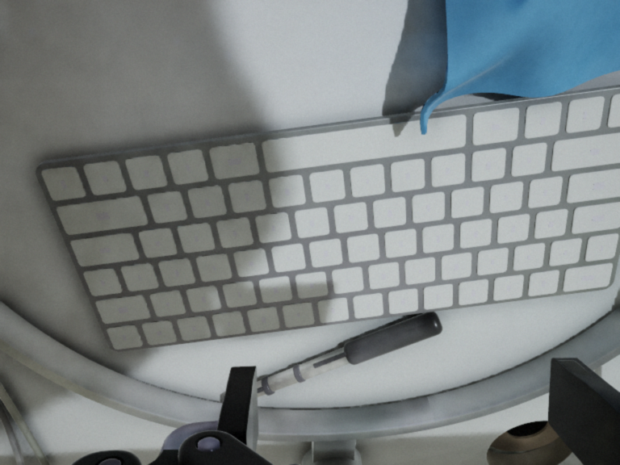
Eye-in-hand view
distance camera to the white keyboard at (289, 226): 258 mm.
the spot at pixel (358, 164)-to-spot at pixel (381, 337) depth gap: 54 mm.
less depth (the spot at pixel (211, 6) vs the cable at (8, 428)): The spot at pixel (211, 6).
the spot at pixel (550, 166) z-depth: 250 mm.
